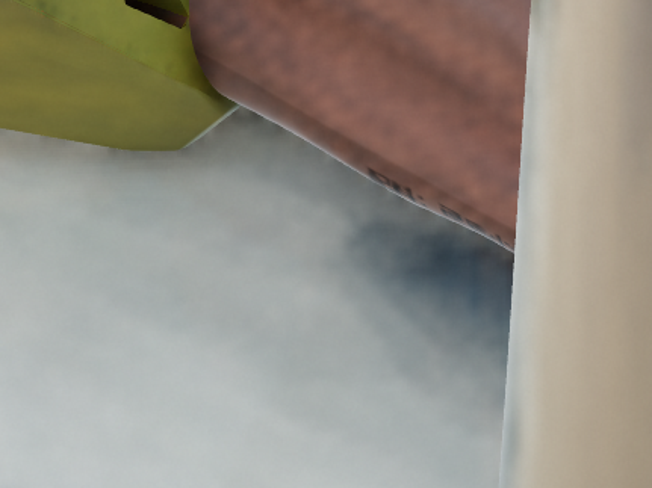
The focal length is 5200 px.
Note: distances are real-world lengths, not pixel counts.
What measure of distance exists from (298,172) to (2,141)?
0.091 feet

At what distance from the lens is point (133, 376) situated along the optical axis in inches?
18.04

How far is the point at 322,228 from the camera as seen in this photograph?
0.475 meters

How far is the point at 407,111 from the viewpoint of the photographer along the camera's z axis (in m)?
0.450

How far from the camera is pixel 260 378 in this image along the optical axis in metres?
0.458

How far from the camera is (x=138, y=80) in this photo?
0.464 metres

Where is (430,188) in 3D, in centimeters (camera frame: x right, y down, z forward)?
(0.9, -0.5, 45.0)

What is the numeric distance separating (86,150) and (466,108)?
0.162ft

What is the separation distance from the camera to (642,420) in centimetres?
31.5

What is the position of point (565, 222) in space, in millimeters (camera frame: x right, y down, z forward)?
(14, -1, 311)

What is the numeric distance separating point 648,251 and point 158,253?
168mm

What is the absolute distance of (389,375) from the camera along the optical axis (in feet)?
1.505

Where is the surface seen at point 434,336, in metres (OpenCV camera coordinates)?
(0.010, 0.008, 0.463)

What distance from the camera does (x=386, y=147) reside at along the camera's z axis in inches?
17.79

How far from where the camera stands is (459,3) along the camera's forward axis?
455 mm
